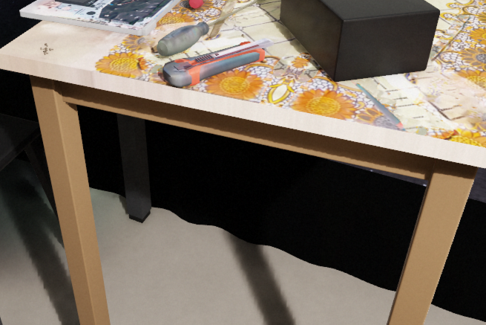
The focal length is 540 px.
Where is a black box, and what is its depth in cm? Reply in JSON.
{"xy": [395, 39], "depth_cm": 65.9}
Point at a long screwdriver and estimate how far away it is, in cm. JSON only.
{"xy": [182, 34], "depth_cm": 72.9}
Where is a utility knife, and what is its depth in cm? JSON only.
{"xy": [231, 55], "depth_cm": 69.8}
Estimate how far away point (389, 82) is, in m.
0.68
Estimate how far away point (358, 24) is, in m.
0.64
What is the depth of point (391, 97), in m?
0.65
